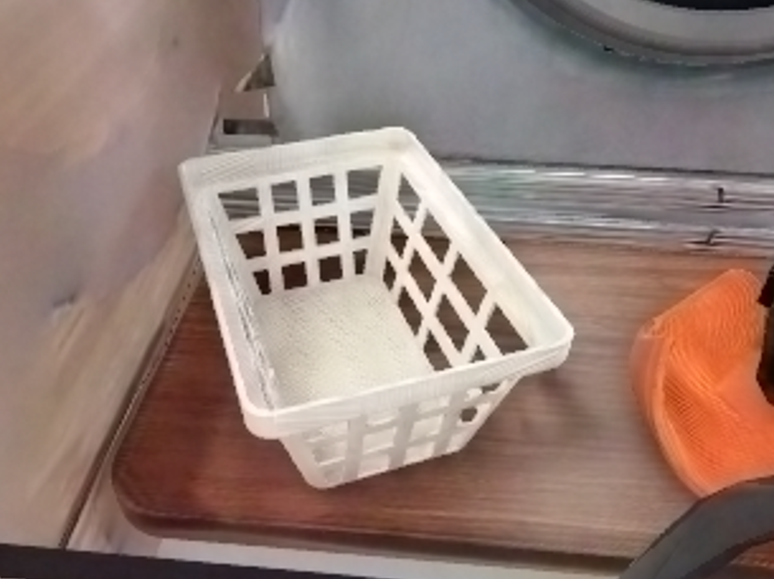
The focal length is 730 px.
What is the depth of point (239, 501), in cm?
24.9
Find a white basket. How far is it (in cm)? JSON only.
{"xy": [326, 341], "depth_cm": 30.7}
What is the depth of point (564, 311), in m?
0.326
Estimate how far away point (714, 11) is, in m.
0.285
